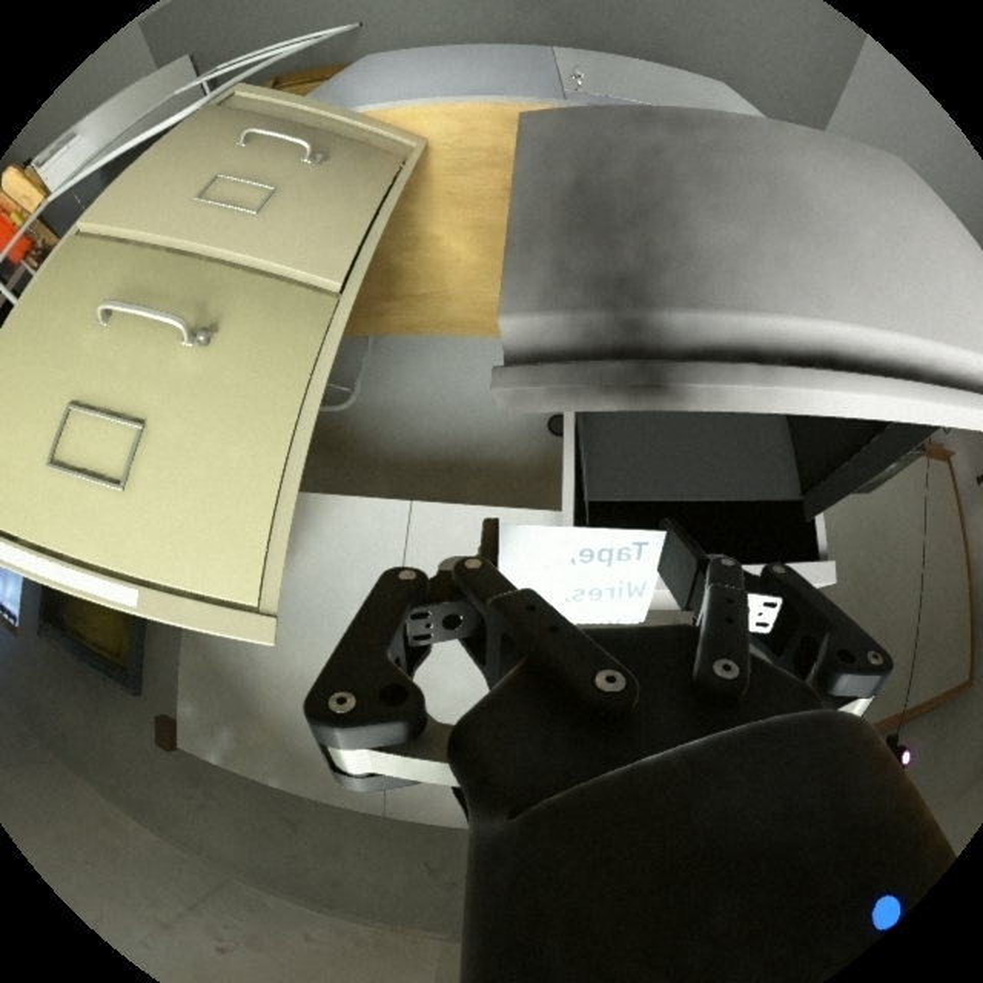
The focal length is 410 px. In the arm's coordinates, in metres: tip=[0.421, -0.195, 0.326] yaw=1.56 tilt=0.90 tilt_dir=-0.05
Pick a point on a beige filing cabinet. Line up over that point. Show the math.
Beige filing cabinet: at (129, 406)
Where the gripper would land: (561, 161)
Gap right in the image ≈ -0.339 m
Gap up in the image ≈ -0.037 m
Image right, in the arm's axes = (cos(yaw), sin(yaw)) = (cos(1.56), sin(1.56)) = (0.011, 1.000)
Image up, in the arm's axes = (-sin(yaw), cos(yaw)) = (-1.000, 0.011)
Move = gap right * image right + gap up * image up = -0.339 * (0.011, 1.000) + (-0.037) * (-1.000, 0.011) = (0.033, -0.339) m
New position = tip + move = (0.421, -0.195) + (0.033, -0.339) = (0.454, -0.534) m
Distance to move = sqrt(0.033^2 + (-0.339)^2) = 0.341 m
Lined up to begin with (within 0.02 m)? 0.341 >= 0.02, so no
